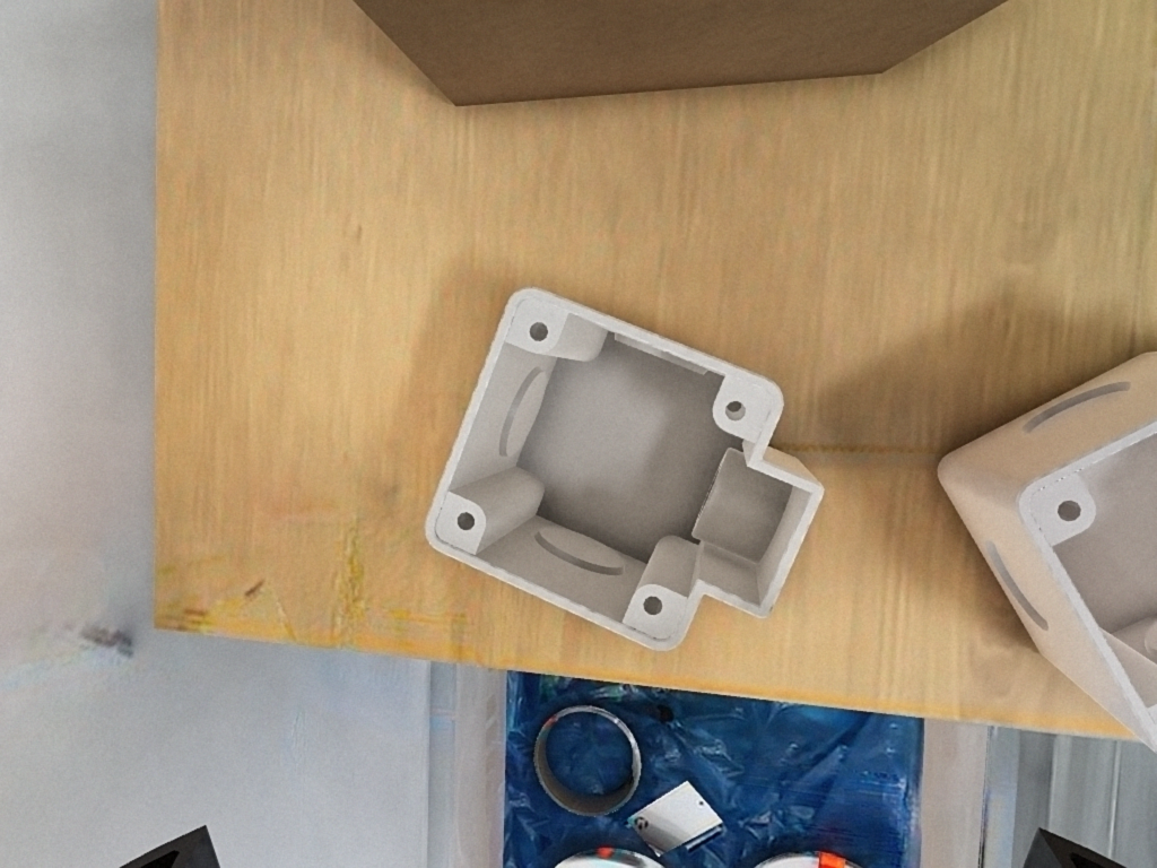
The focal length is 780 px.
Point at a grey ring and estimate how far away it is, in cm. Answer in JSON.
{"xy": [586, 805], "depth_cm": 58.7}
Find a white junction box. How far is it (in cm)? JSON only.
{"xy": [608, 421], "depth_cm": 20.0}
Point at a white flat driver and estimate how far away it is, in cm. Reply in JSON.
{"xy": [688, 810], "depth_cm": 58.0}
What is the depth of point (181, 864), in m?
0.085
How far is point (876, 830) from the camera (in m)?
0.546
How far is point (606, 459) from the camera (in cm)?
20.1
